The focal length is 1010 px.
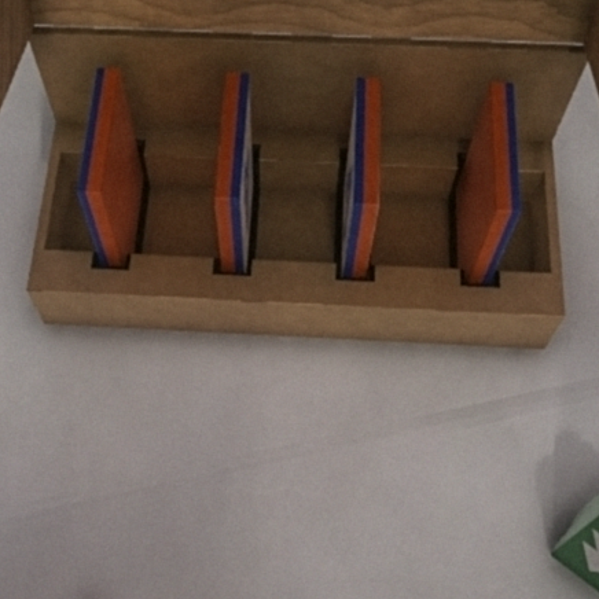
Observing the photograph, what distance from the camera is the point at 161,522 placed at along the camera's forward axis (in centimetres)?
35.4

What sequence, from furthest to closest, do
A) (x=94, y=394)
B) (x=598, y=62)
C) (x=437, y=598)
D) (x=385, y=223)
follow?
(x=385, y=223)
(x=94, y=394)
(x=437, y=598)
(x=598, y=62)

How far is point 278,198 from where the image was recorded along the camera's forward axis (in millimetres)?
400

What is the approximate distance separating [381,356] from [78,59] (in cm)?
15.4

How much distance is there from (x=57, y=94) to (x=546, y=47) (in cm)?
17.4

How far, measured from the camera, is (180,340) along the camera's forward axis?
38.3 cm

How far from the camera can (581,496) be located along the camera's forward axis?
1.186 ft

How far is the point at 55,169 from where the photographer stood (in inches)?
14.89

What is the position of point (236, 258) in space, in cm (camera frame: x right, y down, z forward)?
(-2.2, -1.4, 35.6)

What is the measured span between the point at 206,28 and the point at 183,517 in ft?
0.553

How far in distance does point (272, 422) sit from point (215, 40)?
0.449 ft

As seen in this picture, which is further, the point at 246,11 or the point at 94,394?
the point at 94,394

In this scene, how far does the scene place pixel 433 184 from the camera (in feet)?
1.290

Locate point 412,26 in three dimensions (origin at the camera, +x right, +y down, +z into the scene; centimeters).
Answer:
(3.7, -9.0, 33.6)

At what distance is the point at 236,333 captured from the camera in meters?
0.383

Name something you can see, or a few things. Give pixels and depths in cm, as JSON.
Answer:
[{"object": "number tile", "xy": [477, 224], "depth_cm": 35.0}]

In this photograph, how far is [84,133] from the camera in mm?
385
